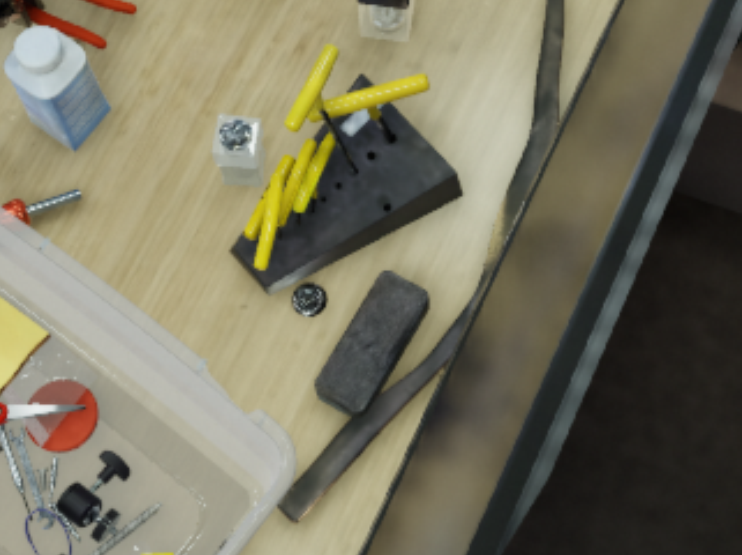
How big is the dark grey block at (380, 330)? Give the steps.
Actual size ≈ 12.7 cm
Edge pixels: (335, 407), (410, 282)
Size in pixels = √((410 - 335)² + (407 - 282)²) = 146 px
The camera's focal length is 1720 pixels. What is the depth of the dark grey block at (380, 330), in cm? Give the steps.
Distance = focal length · actual size / size in pixels = 1720 · 12.7 / 146 = 149.6 cm
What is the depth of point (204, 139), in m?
1.578
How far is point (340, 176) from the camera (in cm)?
152.9
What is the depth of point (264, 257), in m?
1.375
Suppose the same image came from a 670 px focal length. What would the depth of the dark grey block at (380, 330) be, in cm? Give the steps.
Distance = focal length · actual size / size in pixels = 670 · 12.7 / 146 = 58.3 cm
